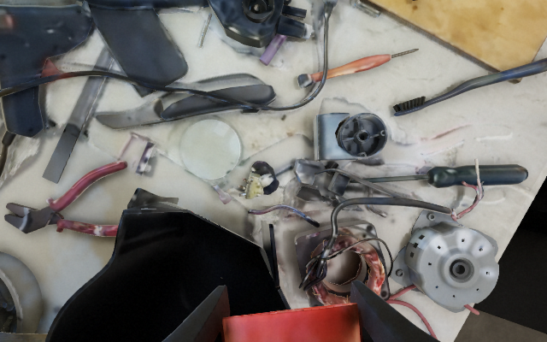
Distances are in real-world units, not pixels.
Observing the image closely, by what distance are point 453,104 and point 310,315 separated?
0.280 meters

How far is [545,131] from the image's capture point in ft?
0.900

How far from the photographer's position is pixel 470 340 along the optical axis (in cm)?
95.1

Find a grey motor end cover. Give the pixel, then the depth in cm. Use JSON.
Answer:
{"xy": [478, 274], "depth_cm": 25.0}

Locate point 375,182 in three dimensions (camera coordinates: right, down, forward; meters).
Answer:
(0.097, 0.011, 0.269)

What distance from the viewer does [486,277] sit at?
0.830ft

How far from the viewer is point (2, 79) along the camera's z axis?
0.786ft

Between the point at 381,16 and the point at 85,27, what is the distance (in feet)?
0.929

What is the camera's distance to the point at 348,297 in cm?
25.6

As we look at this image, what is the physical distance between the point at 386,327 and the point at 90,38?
1.162 ft

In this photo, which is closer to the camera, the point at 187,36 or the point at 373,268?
the point at 373,268

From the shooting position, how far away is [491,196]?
0.909 ft

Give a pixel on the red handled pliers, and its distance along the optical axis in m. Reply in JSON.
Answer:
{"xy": [32, 223], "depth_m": 0.284}

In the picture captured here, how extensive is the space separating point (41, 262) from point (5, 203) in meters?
0.072

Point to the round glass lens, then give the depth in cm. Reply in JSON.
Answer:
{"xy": [209, 152], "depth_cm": 27.9}

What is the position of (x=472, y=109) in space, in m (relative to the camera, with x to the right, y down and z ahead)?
(0.195, -0.061, 0.277)

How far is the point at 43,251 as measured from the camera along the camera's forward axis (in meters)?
0.294

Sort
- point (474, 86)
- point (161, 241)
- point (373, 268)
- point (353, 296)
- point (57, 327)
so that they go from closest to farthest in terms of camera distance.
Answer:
point (353, 296) < point (57, 327) < point (161, 241) < point (373, 268) < point (474, 86)

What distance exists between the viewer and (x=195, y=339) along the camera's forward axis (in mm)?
68

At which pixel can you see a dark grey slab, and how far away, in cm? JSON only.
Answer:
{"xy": [143, 45], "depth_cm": 28.1}

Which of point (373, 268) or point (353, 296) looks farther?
point (373, 268)

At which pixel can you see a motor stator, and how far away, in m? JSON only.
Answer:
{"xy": [306, 244], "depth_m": 0.256}
